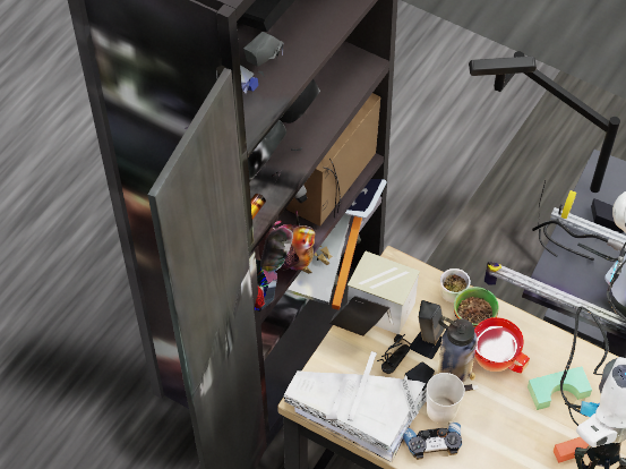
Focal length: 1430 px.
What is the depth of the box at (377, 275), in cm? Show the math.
True size ≈ 15.8 cm
Edge pixels: (356, 268), (411, 288)
Size in pixels = √((411 − 356)² + (288 − 268)²) = 59 px
Distance = focal length × true size / size in pixels = 1430 × 15.8 / 59 = 382.9 cm
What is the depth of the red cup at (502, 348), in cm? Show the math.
True size ≈ 14.5 cm
Edge pixels: (502, 318), (502, 370)
Size in pixels = 370 − 318 = 52 px
Distance = focal length × true size / size in pixels = 1430 × 14.5 / 52 = 398.8 cm
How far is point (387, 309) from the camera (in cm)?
370.3
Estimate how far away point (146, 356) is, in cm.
472.2
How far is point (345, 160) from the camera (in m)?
4.270
